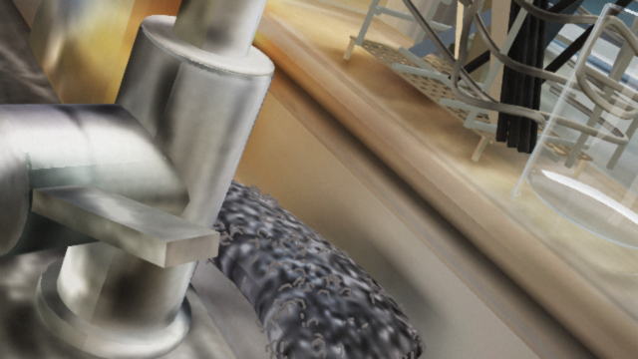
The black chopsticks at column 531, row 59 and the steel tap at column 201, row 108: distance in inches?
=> 7.5
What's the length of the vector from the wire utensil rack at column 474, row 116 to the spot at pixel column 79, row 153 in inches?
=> 8.3
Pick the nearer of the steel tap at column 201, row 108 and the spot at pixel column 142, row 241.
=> spot at pixel column 142, row 241
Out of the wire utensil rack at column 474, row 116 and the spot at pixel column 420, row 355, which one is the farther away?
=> wire utensil rack at column 474, row 116
